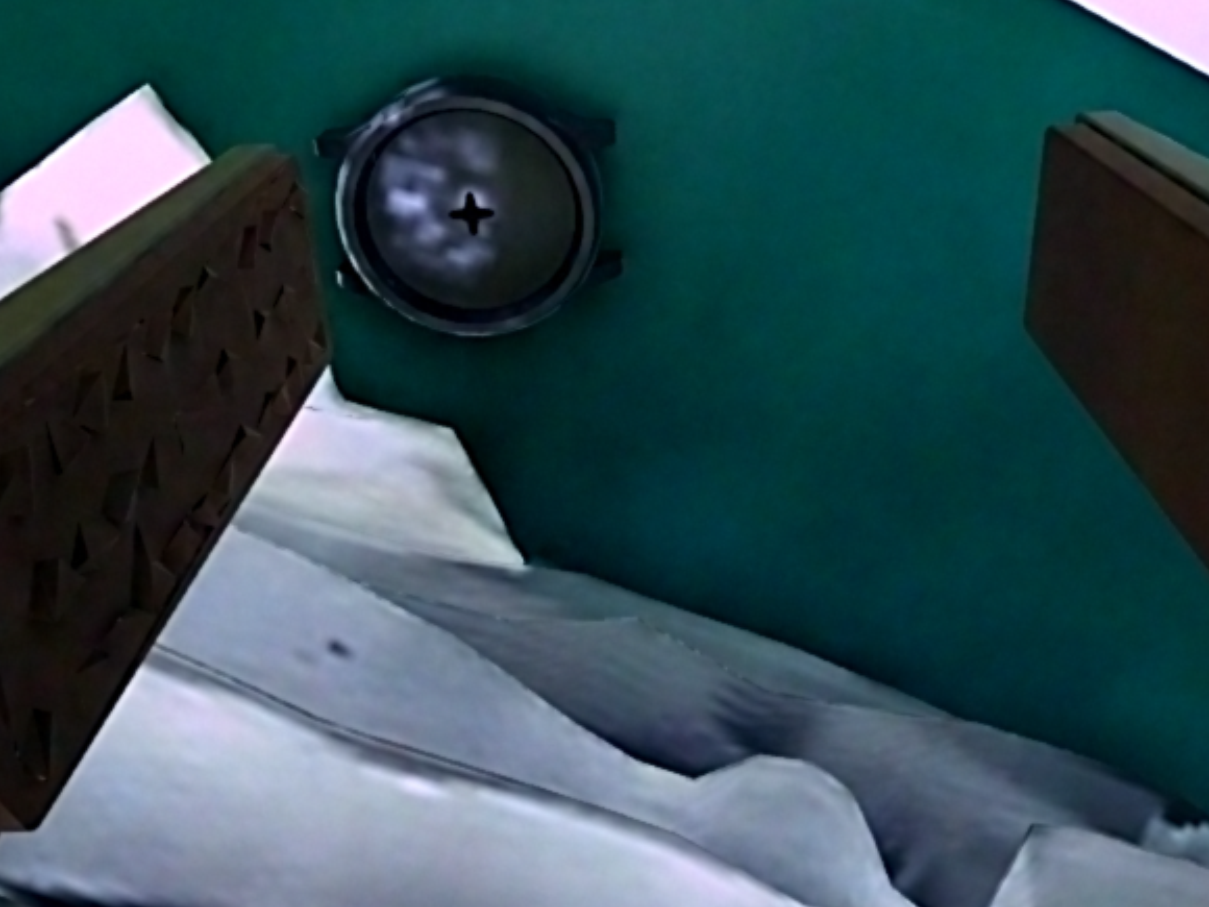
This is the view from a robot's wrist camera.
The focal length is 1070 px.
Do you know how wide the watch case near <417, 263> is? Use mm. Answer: about 48mm
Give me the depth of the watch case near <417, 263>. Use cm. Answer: about 20.3cm
